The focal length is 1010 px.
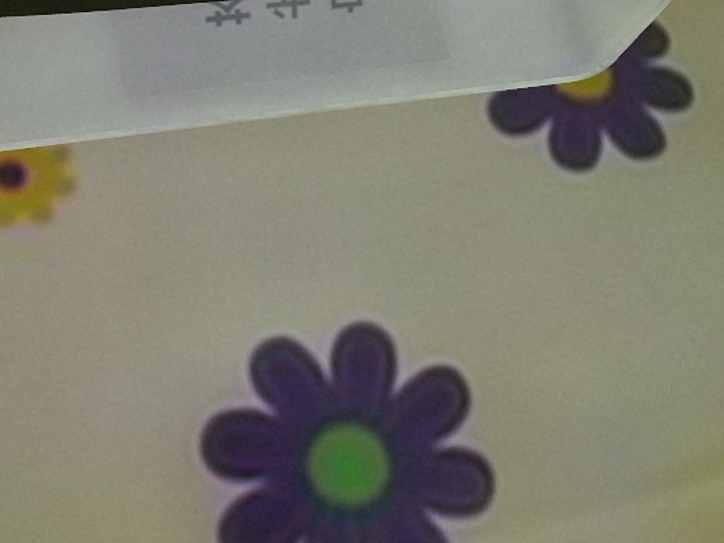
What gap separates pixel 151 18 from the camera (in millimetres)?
221

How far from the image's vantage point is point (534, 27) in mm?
249

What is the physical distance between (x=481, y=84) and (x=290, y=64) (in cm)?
4.6

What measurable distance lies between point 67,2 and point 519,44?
120 mm

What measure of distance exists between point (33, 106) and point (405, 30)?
87mm

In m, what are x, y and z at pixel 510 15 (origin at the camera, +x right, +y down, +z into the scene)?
(0.036, -0.063, 0.248)

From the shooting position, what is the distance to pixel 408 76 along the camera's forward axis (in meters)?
0.236

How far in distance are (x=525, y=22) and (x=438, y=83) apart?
3.0 cm

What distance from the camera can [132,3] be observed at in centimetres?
16.7

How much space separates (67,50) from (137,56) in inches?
0.59

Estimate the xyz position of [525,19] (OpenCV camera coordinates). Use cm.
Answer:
(4.0, -6.2, 24.9)

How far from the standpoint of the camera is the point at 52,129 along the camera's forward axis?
209 mm

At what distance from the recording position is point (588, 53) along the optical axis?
0.248 metres

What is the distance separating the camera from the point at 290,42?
0.751 feet

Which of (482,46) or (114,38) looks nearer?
(114,38)

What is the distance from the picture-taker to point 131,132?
214 mm

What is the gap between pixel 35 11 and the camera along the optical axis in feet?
0.531

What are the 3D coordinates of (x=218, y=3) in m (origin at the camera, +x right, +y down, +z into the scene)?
(-0.033, -0.061, 0.227)

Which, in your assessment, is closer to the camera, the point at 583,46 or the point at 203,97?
the point at 203,97

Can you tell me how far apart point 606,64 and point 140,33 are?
110mm

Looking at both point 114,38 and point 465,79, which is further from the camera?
point 465,79

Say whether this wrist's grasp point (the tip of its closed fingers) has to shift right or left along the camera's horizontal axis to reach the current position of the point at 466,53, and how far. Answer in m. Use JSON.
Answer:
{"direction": "right", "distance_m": 0.026}

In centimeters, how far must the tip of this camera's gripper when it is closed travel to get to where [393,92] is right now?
10.8

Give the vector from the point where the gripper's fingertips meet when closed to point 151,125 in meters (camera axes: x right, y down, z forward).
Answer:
(-0.044, -0.022, 0.084)
